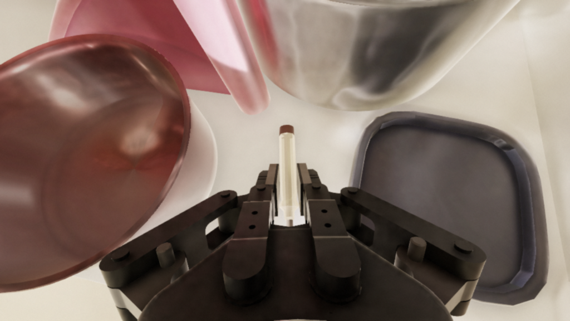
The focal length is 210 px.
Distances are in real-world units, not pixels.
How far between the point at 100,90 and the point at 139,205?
0.109 metres

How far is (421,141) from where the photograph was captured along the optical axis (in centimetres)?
17.9

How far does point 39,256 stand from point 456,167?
0.309 meters

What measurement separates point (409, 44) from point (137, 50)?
0.178 m

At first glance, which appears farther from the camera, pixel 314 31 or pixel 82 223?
pixel 82 223

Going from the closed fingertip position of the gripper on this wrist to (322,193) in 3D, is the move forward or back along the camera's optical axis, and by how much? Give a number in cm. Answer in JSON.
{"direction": "back", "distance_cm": 4.5}

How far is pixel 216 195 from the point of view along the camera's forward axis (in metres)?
0.111

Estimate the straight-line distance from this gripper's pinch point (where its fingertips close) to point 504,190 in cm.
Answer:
16.9

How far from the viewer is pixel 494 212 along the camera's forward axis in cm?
16.0

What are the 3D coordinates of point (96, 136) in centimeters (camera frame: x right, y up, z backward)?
(-17.6, 2.2, -19.8)

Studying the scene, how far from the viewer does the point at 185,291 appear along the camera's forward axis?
2.38 inches

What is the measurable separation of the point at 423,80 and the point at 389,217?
12.9 cm

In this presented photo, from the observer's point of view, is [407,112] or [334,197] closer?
[334,197]

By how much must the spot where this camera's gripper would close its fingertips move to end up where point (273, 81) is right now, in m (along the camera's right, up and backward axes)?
(-0.013, 0.089, -0.047)

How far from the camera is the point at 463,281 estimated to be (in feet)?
0.223

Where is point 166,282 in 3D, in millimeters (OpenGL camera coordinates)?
(-40, -41, -71)

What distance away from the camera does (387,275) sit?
63mm

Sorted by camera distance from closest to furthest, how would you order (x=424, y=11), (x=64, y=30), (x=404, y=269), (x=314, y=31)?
(x=404, y=269) < (x=424, y=11) < (x=314, y=31) < (x=64, y=30)

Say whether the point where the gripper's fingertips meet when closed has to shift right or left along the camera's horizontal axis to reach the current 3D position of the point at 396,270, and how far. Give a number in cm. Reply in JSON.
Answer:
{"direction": "right", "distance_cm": 3.2}

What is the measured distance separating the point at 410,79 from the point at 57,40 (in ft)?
0.830

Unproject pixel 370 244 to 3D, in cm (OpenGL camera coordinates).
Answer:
(4.1, -4.0, -10.1)

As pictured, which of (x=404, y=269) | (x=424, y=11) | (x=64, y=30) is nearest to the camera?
(x=404, y=269)

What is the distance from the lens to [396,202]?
0.542ft

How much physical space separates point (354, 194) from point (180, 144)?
6.22 inches

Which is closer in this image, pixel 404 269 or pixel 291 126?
pixel 404 269

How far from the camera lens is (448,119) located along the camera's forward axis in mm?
174

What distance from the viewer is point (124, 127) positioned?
200 millimetres
